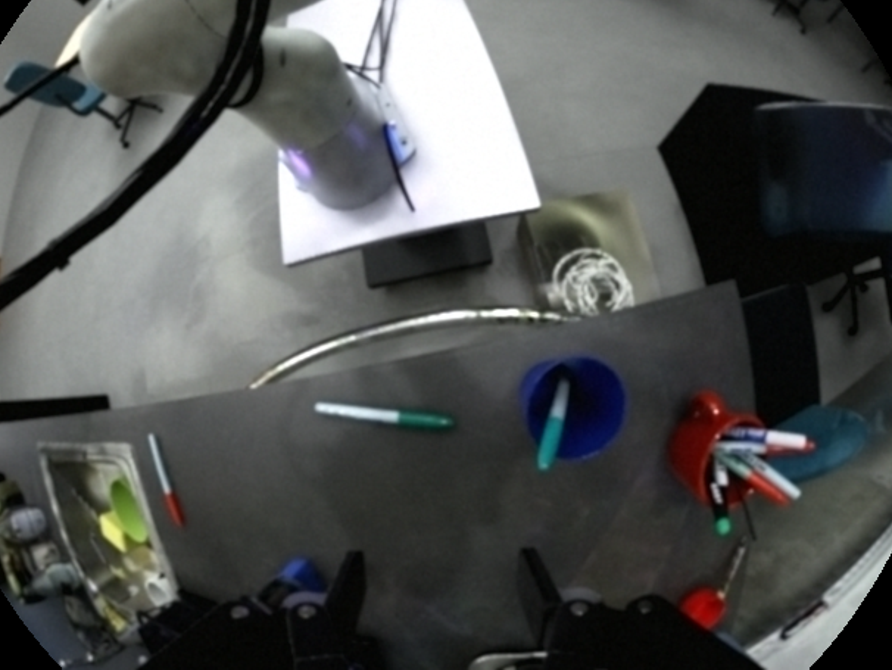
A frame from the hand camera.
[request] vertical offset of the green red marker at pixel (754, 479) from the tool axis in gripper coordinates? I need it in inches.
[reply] 1.9 in down.
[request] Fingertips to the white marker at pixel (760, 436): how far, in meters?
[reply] Roughly 0.311 m.
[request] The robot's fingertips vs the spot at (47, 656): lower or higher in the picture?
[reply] Higher.
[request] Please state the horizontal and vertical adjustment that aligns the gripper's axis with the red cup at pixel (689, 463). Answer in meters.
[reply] 0.232 m to the right / 0.027 m down.
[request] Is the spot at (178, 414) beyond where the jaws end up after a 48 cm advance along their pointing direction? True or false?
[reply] False.
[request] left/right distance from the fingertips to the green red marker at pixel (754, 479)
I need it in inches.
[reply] 11.7 in to the right.
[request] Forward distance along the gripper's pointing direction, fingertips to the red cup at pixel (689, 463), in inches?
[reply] Roughly 5.4 in.
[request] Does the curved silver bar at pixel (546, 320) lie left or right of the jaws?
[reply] Right.
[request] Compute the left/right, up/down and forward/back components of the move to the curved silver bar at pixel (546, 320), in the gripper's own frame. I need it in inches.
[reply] 5.4 in to the right / 4.7 in up / 12.1 in forward.
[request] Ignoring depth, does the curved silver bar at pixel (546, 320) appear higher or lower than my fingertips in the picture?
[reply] Higher.
